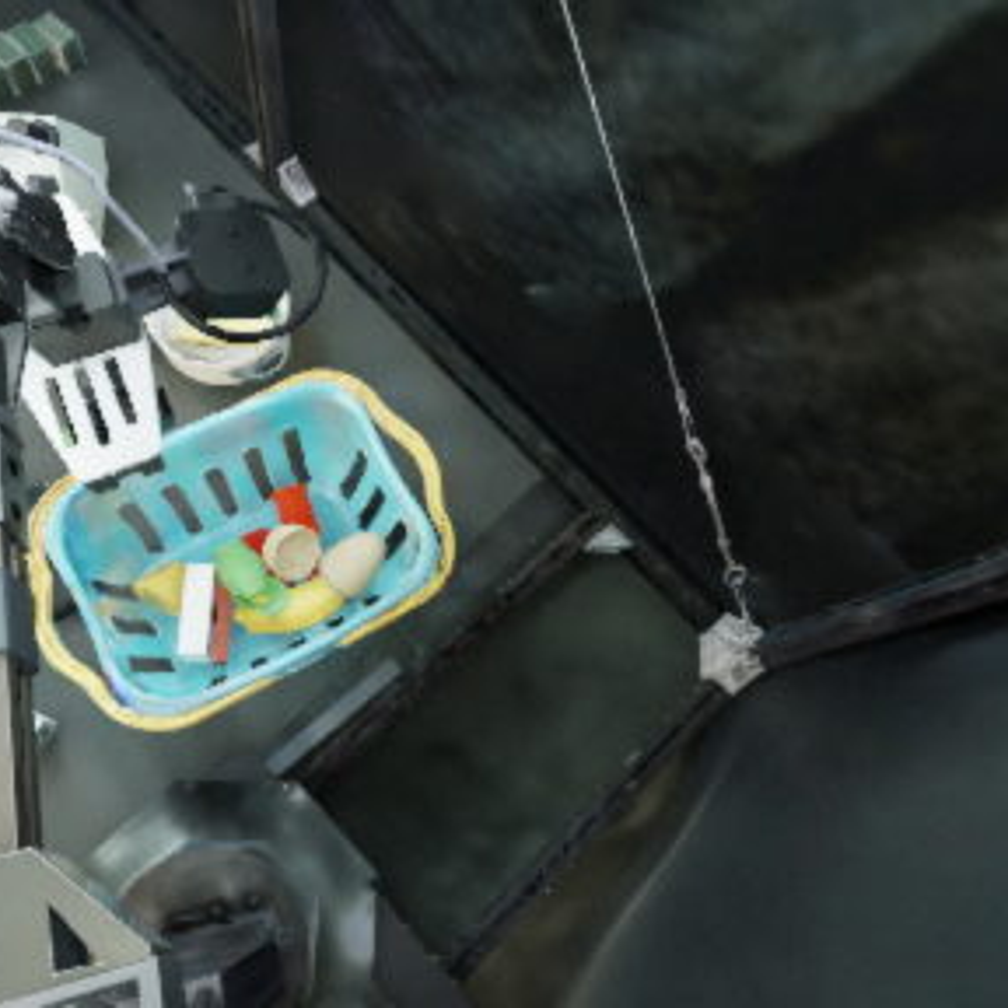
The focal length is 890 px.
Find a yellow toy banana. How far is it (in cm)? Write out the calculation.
Location: (316, 603)
Endpoints: (245, 627), (338, 592)
Apparent size = sqrt((338 - 245)**2 + (627 - 592)**2) = 99 px
Real size ~ 7.5 cm
Depth = focal length * real size / apparent size = 890 * 7.5 / 99 = 67.4 cm
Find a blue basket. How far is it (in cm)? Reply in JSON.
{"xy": [166, 705], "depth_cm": 55.6}
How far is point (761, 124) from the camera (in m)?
0.400
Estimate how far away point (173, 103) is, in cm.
84.5
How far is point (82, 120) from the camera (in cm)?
82.6
